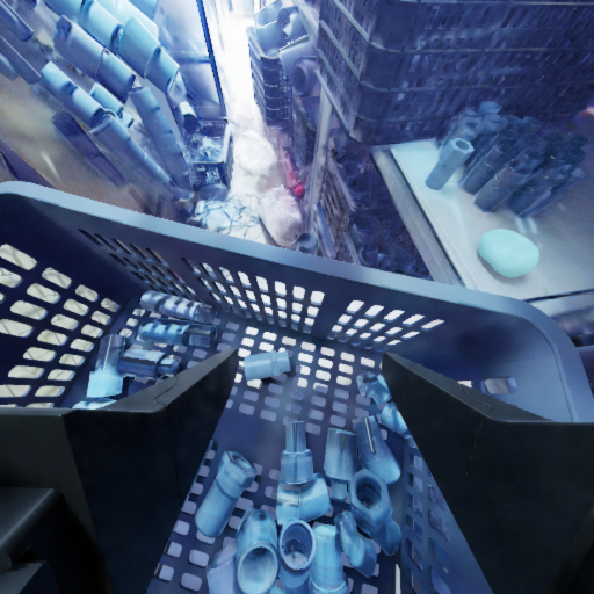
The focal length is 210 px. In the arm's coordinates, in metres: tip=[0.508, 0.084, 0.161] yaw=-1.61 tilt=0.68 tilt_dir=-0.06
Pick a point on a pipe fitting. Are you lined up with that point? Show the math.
Pipe fitting: pixel (366, 560)
Going straight down, the gripper lands at: (295, 379)
Offset right in the image ~ 0.070 m
Offset up in the image ~ -0.156 m
Image right, in the arm's axes = (cos(yaw), sin(yaw)) = (cos(-1.61), sin(-1.61)) = (-0.039, -0.999)
Image up, in the arm's axes = (-sin(yaw), cos(yaw)) = (0.999, -0.039)
Move = offset right * image right + offset up * image up = 0.070 * (-0.039, -0.999) + (-0.156) * (0.999, -0.039) = (-0.159, -0.064) m
Goal = tip + move = (0.508, 0.084) + (-0.159, -0.064) = (0.349, 0.020) m
Length of the move = sqrt((-0.159)**2 + (-0.064)**2) = 0.171 m
Lined up (within 0.02 m)? 0.171 >= 0.02, so no
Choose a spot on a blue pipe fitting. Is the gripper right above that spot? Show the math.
Blue pipe fitting: pixel (269, 361)
Going straight down, the gripper lands at: (295, 379)
Offset right in the image ~ -0.034 m
Offset up in the image ~ 0.019 m
Image right, in the arm's axes = (cos(yaw), sin(yaw)) = (cos(-1.61), sin(-1.61)) = (-0.039, -0.999)
Image up, in the arm's axes = (-sin(yaw), cos(yaw)) = (0.999, -0.039)
Move = offset right * image right + offset up * image up = -0.034 * (-0.039, -0.999) + 0.019 * (0.999, -0.039) = (0.020, 0.033) m
Goal = tip + move = (0.508, 0.084) + (0.020, 0.033) = (0.528, 0.117) m
Length of the move = sqrt(0.020**2 + 0.033**2) = 0.039 m
Lined up (within 0.02 m)? 0.039 >= 0.02, so no
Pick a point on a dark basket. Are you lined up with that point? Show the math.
Dark basket: pixel (376, 95)
Going straight down, the gripper lands at: (295, 379)
Offset right in the image ~ 0.098 m
Offset up in the image ~ 0.375 m
Image right, in the arm's axes = (cos(yaw), sin(yaw)) = (cos(-1.61), sin(-1.61)) = (-0.039, -0.999)
Image up, in the arm's axes = (-sin(yaw), cos(yaw)) = (0.999, -0.039)
Move = offset right * image right + offset up * image up = 0.098 * (-0.039, -0.999) + 0.375 * (0.999, -0.039) = (0.371, -0.113) m
Goal = tip + move = (0.508, 0.084) + (0.371, -0.113) = (0.879, -0.029) m
Length of the move = sqrt(0.371**2 + (-0.113)**2) = 0.388 m
Lined up (within 0.02 m)? 0.388 >= 0.02, so no
